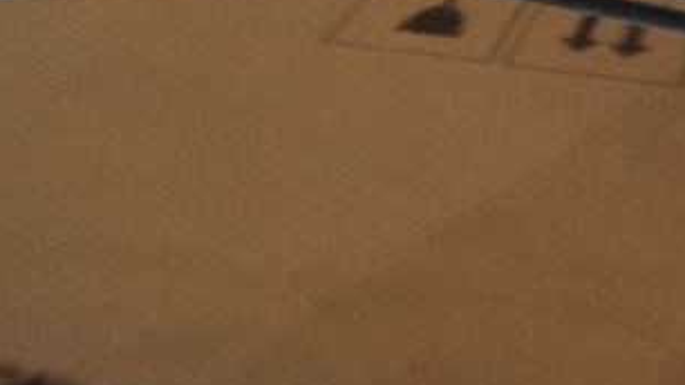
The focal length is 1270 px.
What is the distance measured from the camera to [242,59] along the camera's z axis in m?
0.29

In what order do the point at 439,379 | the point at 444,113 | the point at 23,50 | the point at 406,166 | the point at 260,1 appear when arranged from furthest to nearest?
the point at 260,1 > the point at 23,50 > the point at 444,113 > the point at 406,166 > the point at 439,379

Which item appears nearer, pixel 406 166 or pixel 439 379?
pixel 439 379

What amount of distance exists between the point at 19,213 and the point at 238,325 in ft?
0.18

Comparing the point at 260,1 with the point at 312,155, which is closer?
the point at 312,155

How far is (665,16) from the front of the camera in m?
0.12

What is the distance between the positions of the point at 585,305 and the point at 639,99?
80mm

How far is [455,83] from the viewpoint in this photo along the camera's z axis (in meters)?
0.28

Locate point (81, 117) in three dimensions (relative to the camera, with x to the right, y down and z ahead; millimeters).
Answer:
(-54, -15, 262)

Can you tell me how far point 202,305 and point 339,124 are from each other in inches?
2.68

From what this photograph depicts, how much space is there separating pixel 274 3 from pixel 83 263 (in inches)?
4.87

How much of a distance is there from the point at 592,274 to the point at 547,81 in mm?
77

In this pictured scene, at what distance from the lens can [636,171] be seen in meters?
0.24

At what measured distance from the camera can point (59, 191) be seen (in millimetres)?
235

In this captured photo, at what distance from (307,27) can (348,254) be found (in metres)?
0.10

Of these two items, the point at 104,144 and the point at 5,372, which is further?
the point at 104,144

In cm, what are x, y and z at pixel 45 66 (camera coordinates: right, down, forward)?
(-6.6, -2.8, 28.5)

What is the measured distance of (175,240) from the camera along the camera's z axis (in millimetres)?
219

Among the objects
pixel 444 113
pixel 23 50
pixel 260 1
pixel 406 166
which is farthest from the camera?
pixel 260 1

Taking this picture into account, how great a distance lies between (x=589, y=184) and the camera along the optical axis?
235mm

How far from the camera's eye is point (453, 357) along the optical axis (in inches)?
7.45

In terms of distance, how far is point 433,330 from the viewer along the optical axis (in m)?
0.20

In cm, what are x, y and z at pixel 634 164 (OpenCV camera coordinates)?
(5.6, -0.5, 24.1)
